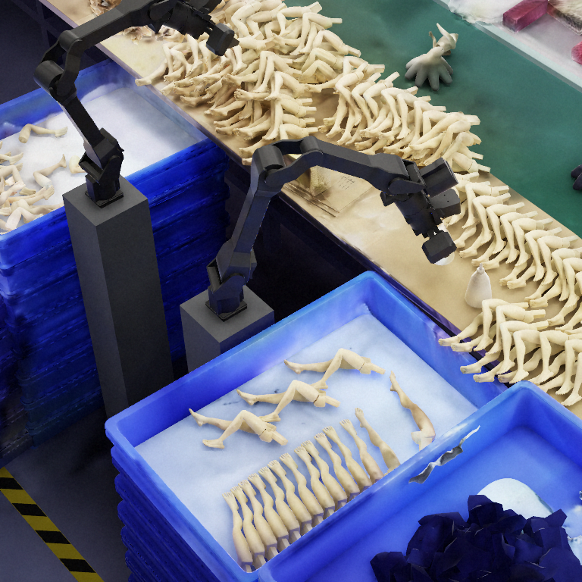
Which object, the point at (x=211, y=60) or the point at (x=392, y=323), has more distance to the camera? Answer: the point at (x=211, y=60)
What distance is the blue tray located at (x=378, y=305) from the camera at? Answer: around 3.02 m
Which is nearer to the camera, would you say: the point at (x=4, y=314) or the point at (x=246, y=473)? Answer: the point at (x=246, y=473)
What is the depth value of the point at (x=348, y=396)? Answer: around 2.89 m
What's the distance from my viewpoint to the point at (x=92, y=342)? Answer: around 3.57 m
